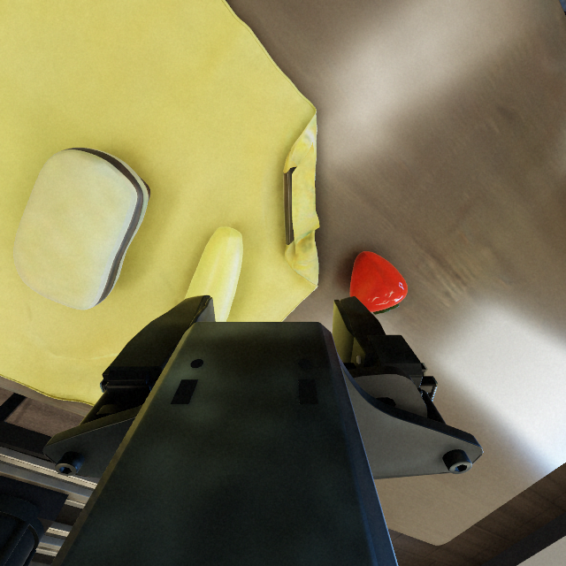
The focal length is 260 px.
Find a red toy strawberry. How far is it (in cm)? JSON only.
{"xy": [377, 292], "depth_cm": 17.9}
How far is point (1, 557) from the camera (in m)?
0.207
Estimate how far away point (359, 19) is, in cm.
15.1
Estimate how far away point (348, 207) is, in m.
0.192
